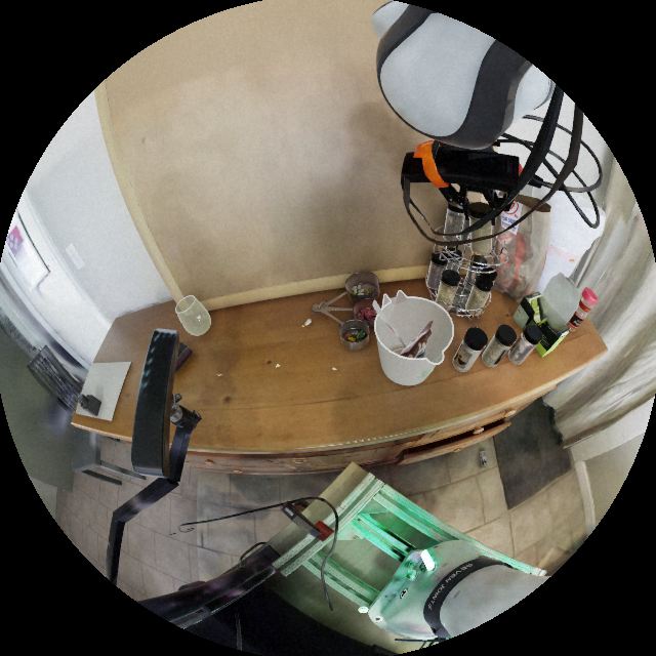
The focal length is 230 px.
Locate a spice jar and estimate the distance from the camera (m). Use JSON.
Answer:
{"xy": [479, 284], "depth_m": 0.411}

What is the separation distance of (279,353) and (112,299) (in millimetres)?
868

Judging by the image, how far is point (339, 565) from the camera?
268 millimetres

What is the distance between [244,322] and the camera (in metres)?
0.571

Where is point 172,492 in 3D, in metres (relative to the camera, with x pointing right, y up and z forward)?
(-0.992, -1.051, 0.965)

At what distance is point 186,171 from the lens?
344 mm

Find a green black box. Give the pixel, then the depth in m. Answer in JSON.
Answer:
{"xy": [557, 302], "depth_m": 0.350}

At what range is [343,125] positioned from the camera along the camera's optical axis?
32.1 centimetres

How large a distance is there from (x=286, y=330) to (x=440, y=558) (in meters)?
0.549

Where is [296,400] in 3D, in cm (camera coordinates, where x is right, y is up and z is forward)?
(-5.9, -13.6, 41.6)

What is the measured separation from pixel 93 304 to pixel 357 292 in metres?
1.153

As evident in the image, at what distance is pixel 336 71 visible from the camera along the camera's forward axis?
0.233 metres

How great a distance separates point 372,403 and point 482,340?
22.7 centimetres

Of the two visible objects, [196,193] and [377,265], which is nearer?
[196,193]

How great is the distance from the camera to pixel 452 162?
16.9cm

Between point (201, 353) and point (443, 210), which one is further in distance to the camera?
point (201, 353)

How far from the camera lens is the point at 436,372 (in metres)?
0.413

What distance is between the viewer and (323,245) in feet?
1.686

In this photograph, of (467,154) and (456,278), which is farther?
(456,278)
